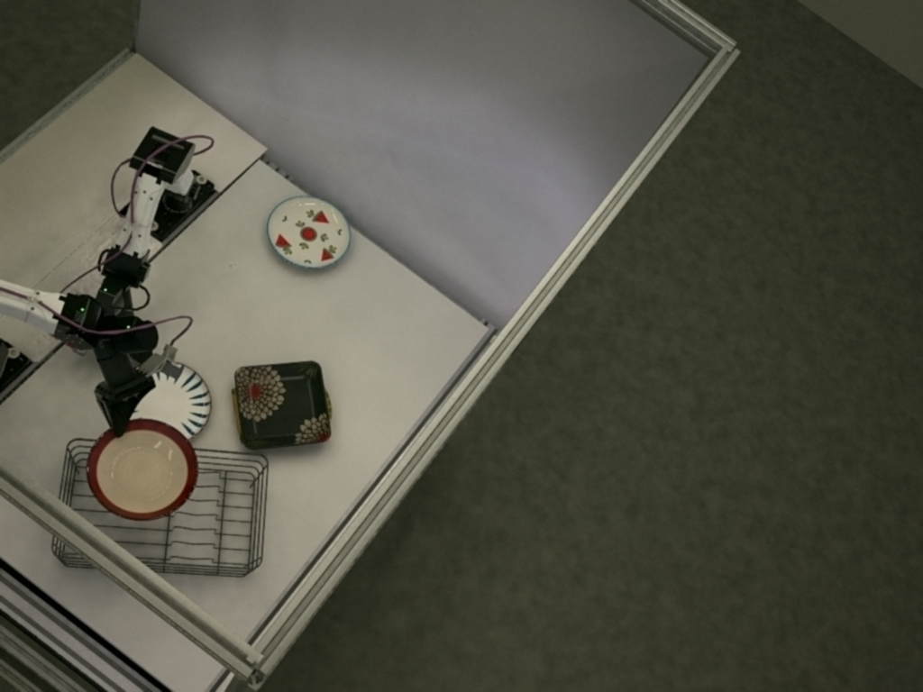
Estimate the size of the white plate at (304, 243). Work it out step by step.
True size ≈ 20.2 cm
Edge pixels: (266, 232), (350, 232)
Size in pixels = 350 - 266 = 84 px
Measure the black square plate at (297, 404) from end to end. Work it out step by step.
True size ≈ 19.3 cm
Edge pixels: (238, 409), (326, 400)
Size in pixels = √((326 - 238)² + (409 - 400)²) = 88 px
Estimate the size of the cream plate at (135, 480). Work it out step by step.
True size ≈ 20.1 cm
Edge pixels: (86, 469), (198, 469)
Size in pixels = 198 - 86 = 112 px
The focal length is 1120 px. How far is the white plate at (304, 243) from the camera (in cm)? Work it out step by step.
Depth = focal length · true size / size in pixels = 1120 · 20.2 / 84 = 269.3 cm
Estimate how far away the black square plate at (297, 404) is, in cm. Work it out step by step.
Depth = focal length · true size / size in pixels = 1120 · 19.3 / 88 = 245.6 cm
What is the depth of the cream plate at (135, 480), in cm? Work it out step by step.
Depth = focal length · true size / size in pixels = 1120 · 20.1 / 112 = 201.0 cm
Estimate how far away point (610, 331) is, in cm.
379.1
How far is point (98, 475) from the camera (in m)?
2.088
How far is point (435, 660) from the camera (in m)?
3.134
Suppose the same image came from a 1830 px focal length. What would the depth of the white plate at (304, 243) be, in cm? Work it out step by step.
Depth = focal length · true size / size in pixels = 1830 · 20.2 / 84 = 440.1 cm
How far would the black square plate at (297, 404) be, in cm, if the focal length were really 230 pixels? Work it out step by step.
Depth = focal length · true size / size in pixels = 230 · 19.3 / 88 = 50.4 cm
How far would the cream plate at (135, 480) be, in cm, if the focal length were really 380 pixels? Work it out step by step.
Depth = focal length · true size / size in pixels = 380 · 20.1 / 112 = 68.2 cm
